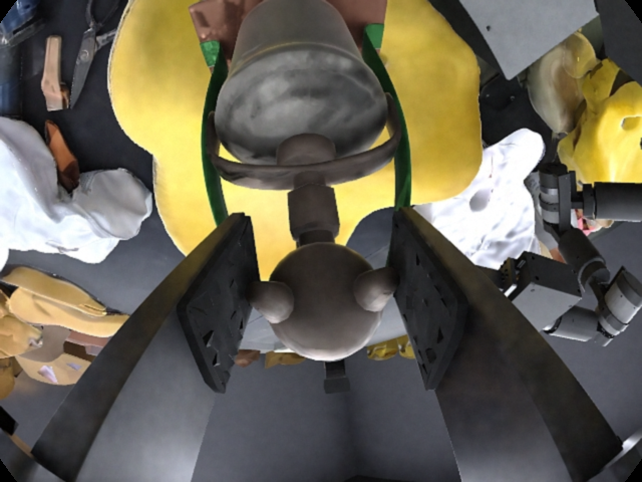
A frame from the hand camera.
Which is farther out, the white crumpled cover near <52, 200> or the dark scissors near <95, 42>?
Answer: the white crumpled cover
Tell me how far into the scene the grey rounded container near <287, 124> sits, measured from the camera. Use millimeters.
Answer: 118 mm
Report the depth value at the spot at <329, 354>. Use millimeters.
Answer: 72 mm
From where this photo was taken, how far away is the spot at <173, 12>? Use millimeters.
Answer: 185 mm
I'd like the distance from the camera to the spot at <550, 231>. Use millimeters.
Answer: 413 mm
